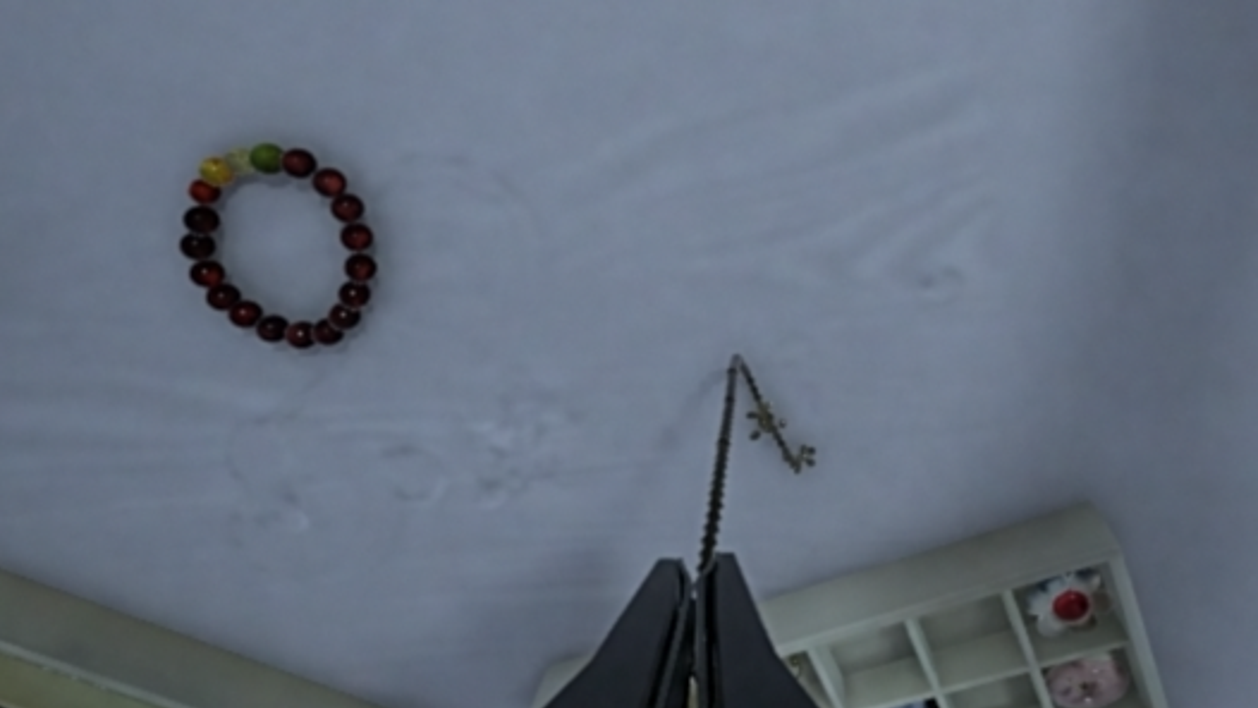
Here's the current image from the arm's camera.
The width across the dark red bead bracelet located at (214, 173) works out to 0.060 m.
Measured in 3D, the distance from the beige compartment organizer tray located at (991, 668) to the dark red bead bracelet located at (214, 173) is 0.326 m.
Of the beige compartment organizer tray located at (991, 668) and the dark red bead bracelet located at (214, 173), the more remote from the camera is the beige compartment organizer tray.
